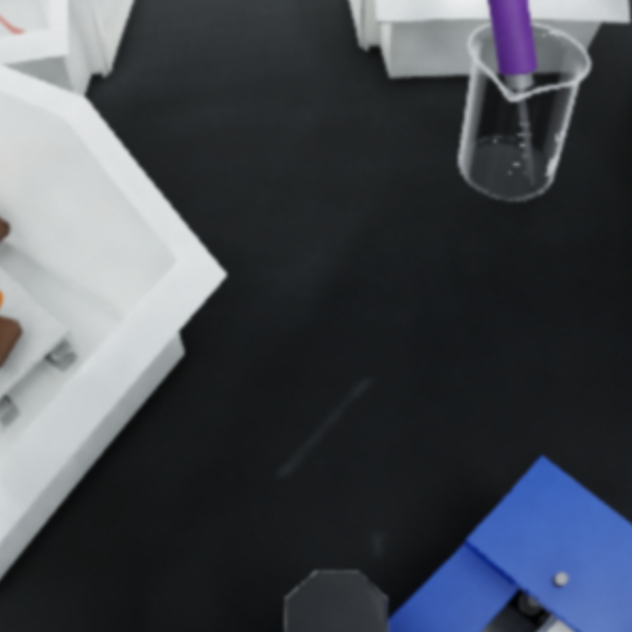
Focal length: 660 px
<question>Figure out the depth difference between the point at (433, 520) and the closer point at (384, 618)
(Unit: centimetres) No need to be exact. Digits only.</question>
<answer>9</answer>
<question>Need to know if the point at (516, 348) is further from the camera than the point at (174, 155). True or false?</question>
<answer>false</answer>
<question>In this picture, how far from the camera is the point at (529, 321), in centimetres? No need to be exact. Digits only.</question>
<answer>27</answer>
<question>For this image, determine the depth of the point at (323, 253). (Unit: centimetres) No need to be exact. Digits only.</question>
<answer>30</answer>
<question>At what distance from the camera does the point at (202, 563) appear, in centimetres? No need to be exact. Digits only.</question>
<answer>22</answer>
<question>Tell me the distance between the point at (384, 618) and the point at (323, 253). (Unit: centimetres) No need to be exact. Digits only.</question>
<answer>19</answer>
